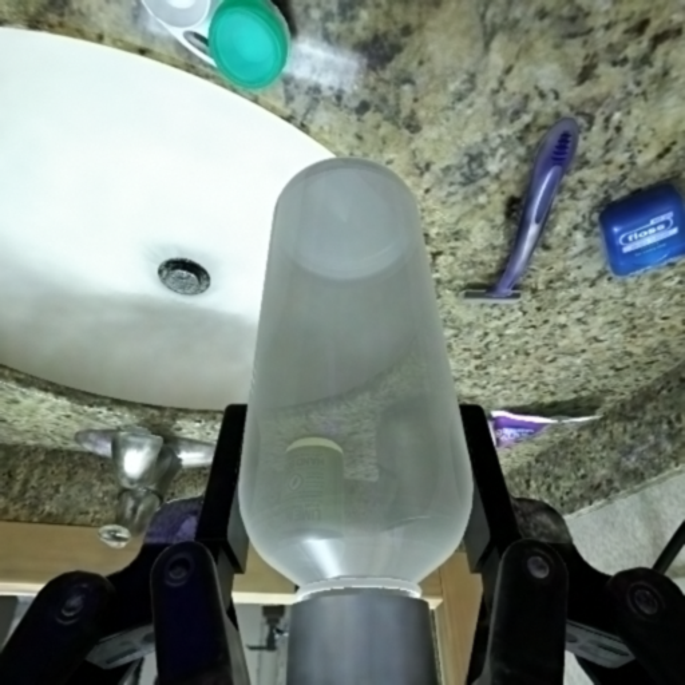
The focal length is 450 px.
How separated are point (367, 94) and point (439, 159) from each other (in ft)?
0.169

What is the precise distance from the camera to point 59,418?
0.456 m

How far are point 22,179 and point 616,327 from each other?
0.511 meters

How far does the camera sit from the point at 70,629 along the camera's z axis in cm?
7.9

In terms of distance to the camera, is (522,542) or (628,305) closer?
(522,542)

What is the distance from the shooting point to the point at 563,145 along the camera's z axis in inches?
8.76

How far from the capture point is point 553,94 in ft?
0.686

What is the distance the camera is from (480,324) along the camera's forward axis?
34.2 centimetres

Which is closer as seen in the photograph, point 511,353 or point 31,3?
point 31,3

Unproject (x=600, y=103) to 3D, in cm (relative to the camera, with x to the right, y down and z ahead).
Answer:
(12.3, -11.4, 21.3)

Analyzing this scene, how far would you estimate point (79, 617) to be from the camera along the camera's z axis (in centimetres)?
8.1

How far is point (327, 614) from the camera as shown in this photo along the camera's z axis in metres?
0.084

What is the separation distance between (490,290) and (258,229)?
0.257 metres

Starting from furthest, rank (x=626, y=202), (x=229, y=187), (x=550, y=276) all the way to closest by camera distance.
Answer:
(x=229, y=187) → (x=550, y=276) → (x=626, y=202)

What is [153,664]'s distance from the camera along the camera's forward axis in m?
0.437

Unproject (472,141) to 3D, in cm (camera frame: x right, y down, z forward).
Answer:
(6.6, -10.3, 22.7)

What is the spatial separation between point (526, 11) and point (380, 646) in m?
0.228
